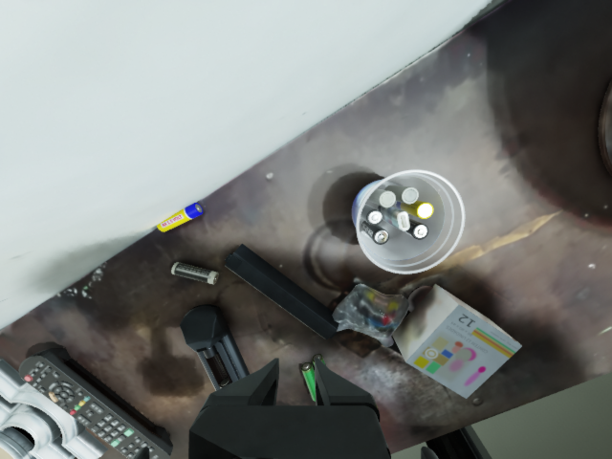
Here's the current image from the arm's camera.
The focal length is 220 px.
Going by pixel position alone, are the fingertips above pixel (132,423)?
Yes.
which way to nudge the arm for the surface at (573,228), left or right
Confirmed: right.
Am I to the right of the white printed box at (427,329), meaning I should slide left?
No.
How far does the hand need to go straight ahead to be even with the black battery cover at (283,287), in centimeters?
Something like 9.0 cm.
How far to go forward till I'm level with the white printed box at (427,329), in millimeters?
66 mm in the pointing direction.
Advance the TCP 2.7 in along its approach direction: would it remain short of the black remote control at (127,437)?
Yes.
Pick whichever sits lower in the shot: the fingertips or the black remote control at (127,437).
In the shot, the black remote control at (127,437) appears lower than the fingertips.
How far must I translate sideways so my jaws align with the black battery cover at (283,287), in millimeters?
That's 19 mm left.
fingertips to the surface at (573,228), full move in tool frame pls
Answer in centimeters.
You'd move 29.2 cm right, 10.0 cm up and 7.7 cm forward.
